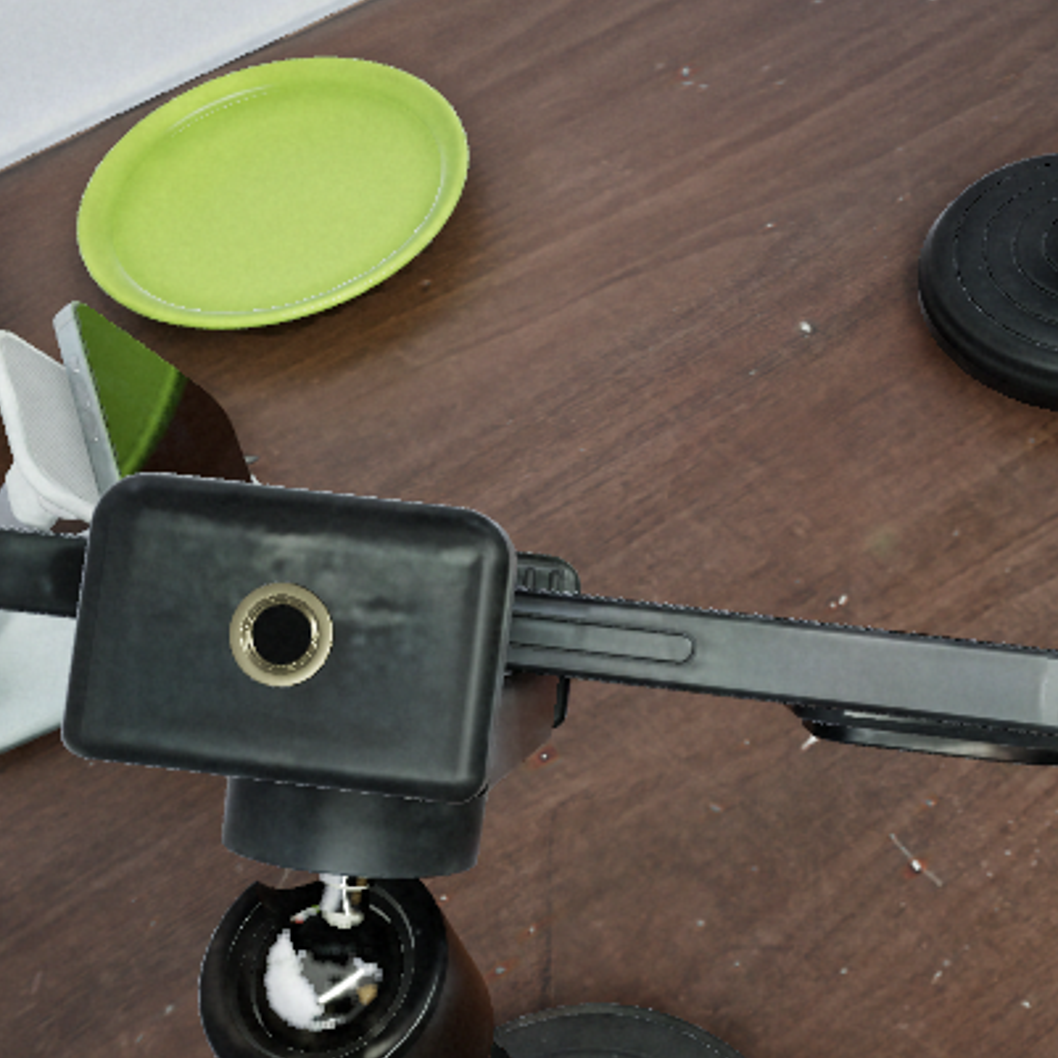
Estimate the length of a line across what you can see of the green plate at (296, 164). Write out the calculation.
True size ≈ 15.1 cm
Edge pixels: (82, 256), (463, 129)
Size in the image = √((463 − 82)² + (256 − 129)²) = 402 px
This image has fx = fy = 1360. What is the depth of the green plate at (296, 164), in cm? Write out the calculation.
Depth = focal length × true size / size in the image = 1360 × 15.1 / 402 = 51.1 cm
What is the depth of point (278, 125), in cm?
55.7
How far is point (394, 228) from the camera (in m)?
0.512
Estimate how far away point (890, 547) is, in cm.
42.0
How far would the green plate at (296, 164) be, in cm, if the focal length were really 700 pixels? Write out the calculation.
Depth = focal length × true size / size in the image = 700 × 15.1 / 402 = 26.3 cm
